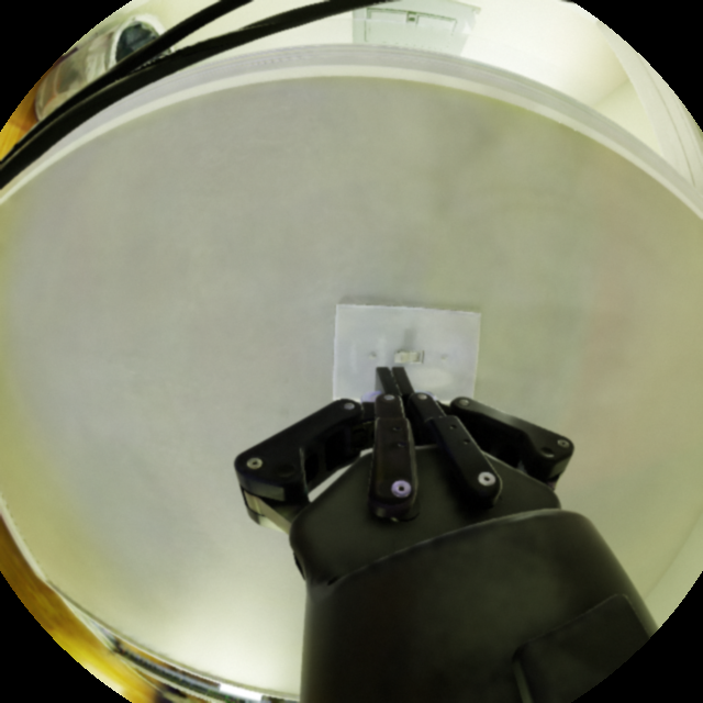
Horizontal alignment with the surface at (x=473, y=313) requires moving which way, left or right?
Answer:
right
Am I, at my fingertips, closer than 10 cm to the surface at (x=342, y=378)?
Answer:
yes
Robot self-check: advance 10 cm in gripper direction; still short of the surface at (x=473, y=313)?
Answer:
no
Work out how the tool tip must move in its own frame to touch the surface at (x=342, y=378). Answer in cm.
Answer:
left: 2.8 cm, then down: 2.4 cm, then forward: 6.1 cm
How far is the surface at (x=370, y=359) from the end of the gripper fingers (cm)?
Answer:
about 6.5 cm
